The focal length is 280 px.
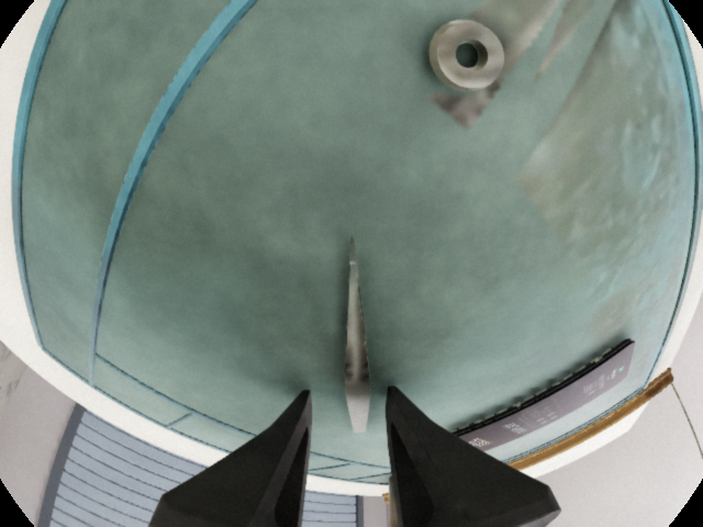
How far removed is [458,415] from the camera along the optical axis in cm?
13.1

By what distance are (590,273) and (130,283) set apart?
0.486 feet

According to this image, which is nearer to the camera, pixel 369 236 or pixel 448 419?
pixel 369 236

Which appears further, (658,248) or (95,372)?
(95,372)

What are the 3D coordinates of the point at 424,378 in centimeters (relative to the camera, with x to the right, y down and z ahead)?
(2.8, 4.4, 10.1)

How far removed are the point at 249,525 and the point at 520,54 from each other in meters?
0.10

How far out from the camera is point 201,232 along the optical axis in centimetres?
6.0

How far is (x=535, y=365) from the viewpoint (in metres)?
0.10

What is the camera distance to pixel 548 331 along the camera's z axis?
0.285 feet

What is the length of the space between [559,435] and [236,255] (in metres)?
0.37

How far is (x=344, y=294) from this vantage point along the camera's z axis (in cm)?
7.3

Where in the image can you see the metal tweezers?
(359,350)

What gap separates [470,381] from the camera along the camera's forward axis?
10.6 cm

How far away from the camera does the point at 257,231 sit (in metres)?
0.06

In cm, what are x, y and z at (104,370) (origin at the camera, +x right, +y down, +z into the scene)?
(-14.5, 6.3, 11.4)

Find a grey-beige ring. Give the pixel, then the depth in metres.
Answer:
[460, 34], 0.032 metres

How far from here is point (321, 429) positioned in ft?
0.45

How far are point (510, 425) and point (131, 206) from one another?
199mm

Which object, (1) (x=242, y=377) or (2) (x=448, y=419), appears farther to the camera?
(2) (x=448, y=419)
